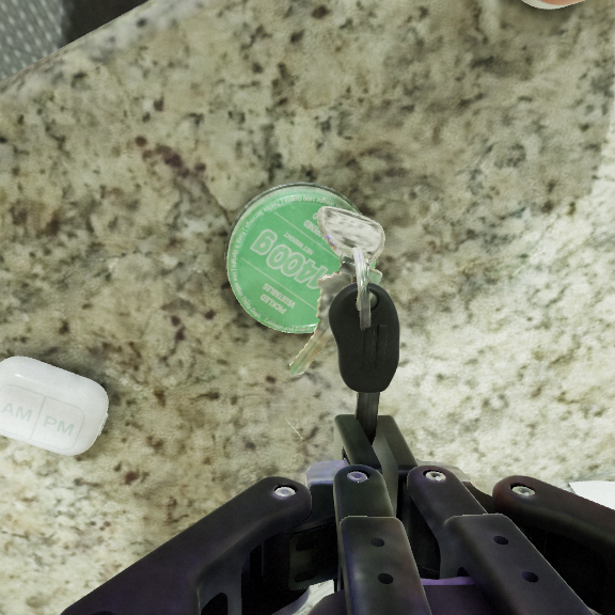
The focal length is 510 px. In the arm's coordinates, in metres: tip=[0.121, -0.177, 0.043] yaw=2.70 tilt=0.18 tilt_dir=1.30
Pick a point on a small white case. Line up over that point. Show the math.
Small white case: at (50, 405)
Spot straight below the gripper: (319, 321)
Offset right in the image ≈ -0.136 m
Offset up in the image ≈ -0.035 m
Image right, in the arm's axes = (cos(yaw), sin(yaw)) = (cos(2.70), sin(2.70)) = (-0.904, 0.427)
Image up, in the arm's axes = (-sin(yaw), cos(yaw)) = (-0.427, -0.904)
Move = offset right × image right + offset up × image up = -0.136 × (-0.904, 0.427) + (-0.035) × (-0.427, -0.904) = (0.138, -0.026) m
New position = tip + move = (0.121, -0.177) + (0.138, -0.026) = (0.259, -0.203) m
Distance to move = √(0.138² + (-0.026)²) = 0.140 m
Already lined up (within 0.02 m)? 0.140 ≥ 0.02, so no
